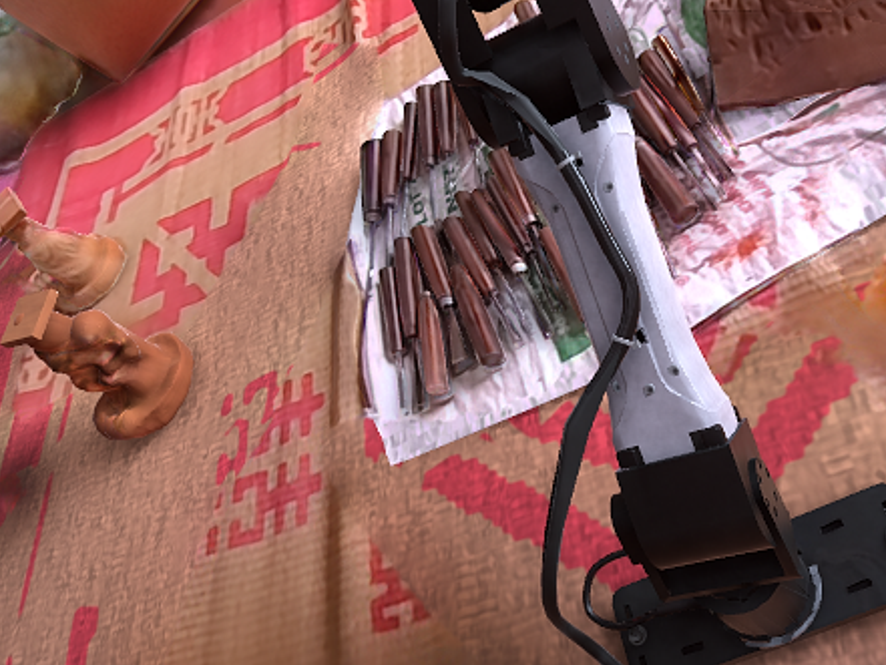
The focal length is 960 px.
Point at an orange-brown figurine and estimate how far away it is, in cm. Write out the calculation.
Location: (131, 410)
Edges: (2, 335), (182, 401)
Apparent size = sqrt((182 - 2)^2 + (401 - 335)^2) = 192 px
Physical size: about 19.3 cm
Distance = focal length * physical size / apparent size = 960 * 19.3 / 192 = 96.5 cm
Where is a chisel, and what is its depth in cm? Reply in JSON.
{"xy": [436, 360], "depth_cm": 84.6}
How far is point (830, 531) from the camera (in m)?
0.605
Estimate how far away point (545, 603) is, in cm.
55.8
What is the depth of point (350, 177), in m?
1.085
